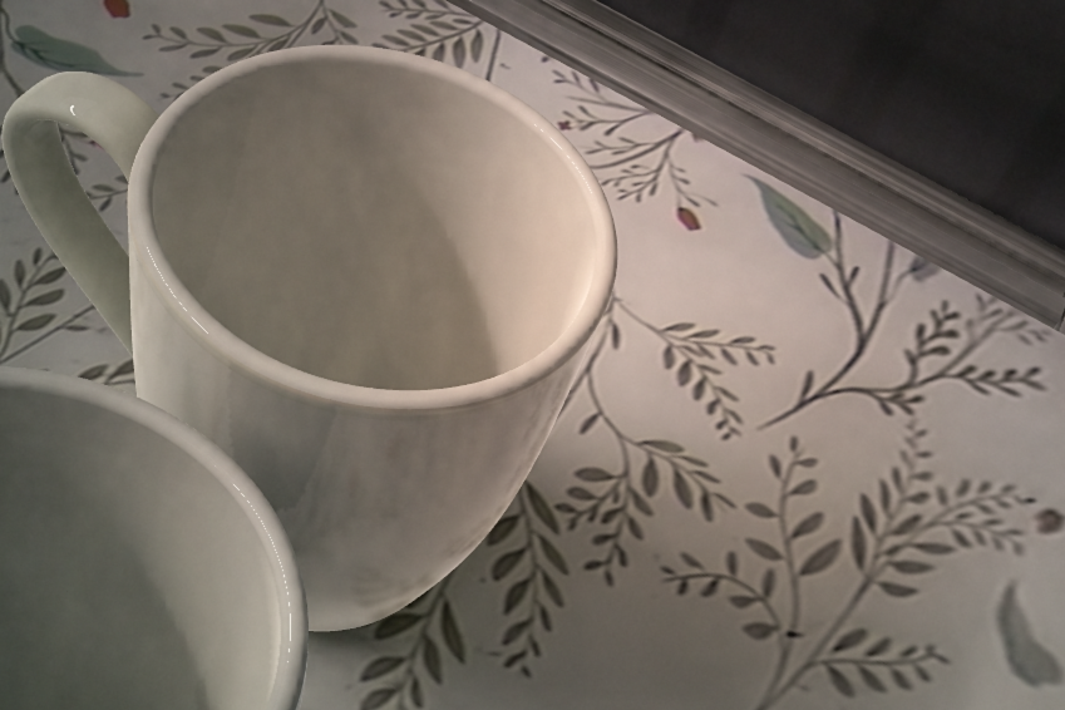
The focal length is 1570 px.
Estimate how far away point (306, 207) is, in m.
0.32
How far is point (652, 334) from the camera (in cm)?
40.4
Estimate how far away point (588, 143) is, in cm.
43.9
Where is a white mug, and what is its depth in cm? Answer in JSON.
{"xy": [280, 301], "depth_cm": 33.3}
